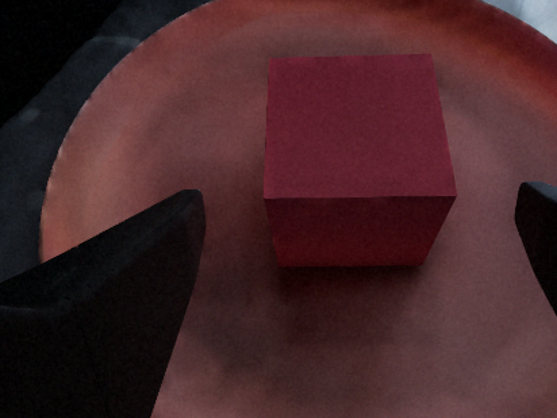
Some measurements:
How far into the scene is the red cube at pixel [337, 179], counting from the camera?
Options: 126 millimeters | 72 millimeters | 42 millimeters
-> 126 millimeters
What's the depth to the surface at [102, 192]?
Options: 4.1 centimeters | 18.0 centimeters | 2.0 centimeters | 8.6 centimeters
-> 18.0 centimeters
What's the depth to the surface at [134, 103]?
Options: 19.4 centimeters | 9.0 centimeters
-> 19.4 centimeters
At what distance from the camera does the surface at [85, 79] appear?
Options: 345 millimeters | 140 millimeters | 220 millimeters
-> 220 millimeters
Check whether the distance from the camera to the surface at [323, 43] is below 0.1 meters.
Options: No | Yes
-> No
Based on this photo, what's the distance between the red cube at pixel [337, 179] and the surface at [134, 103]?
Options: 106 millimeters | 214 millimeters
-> 106 millimeters
